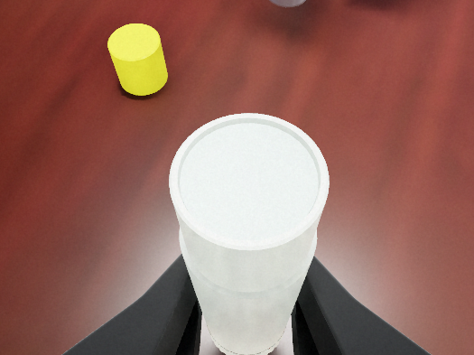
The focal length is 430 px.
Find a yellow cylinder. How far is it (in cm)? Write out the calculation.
Location: (136, 49)
Opposite edges: (114, 67), (162, 51)
Size in pixels = sqrt((162 - 114)^2 + (67 - 51)^2) = 51 px
Actual size ≈ 2.5 cm
Distance = focal length * actual size / size in pixels = 430 * 2.5 / 51 = 21.1 cm
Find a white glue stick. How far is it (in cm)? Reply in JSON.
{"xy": [262, 172], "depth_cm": 6.2}
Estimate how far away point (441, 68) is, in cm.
23.0
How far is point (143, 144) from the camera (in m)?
0.209
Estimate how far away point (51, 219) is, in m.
0.191
